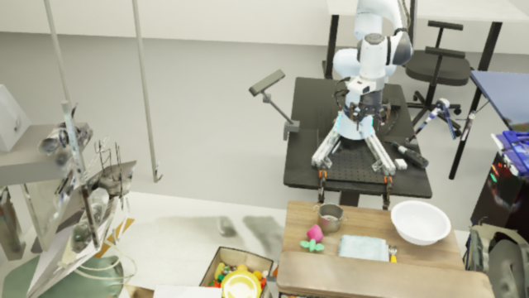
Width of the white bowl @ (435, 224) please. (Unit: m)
0.21 m

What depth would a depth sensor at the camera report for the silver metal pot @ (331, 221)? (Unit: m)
1.72 m

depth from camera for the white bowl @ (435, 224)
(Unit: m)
1.77 m

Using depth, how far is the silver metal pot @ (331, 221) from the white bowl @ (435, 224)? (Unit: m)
0.40 m

